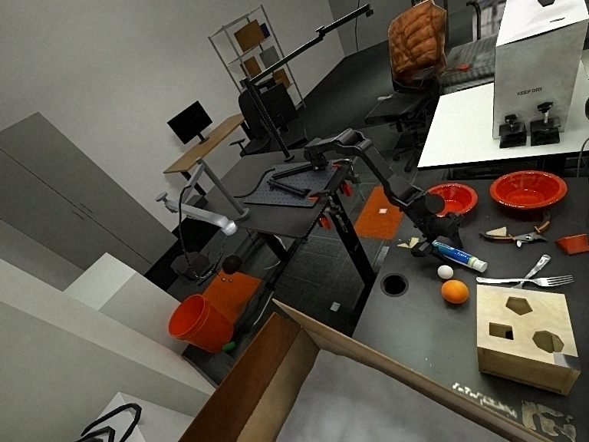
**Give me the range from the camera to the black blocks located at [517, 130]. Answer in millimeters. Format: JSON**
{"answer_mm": 1069}

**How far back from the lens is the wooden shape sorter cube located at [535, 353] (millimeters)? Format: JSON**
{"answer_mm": 450}

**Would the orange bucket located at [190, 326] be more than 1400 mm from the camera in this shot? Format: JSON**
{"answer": true}

